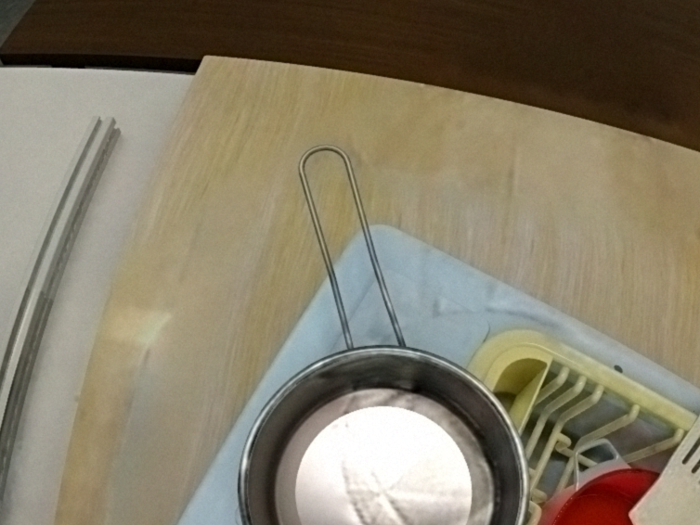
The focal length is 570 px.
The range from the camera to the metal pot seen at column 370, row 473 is 20.6 cm.
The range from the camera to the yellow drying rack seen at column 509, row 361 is 22.6 cm.
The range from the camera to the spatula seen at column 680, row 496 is 19.7 cm.
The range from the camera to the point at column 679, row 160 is 39.0 cm.
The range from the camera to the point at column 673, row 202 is 37.2 cm.
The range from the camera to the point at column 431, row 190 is 37.1 cm.
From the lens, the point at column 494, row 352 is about 22.7 cm away.
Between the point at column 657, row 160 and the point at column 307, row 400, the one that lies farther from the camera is the point at column 657, row 160.
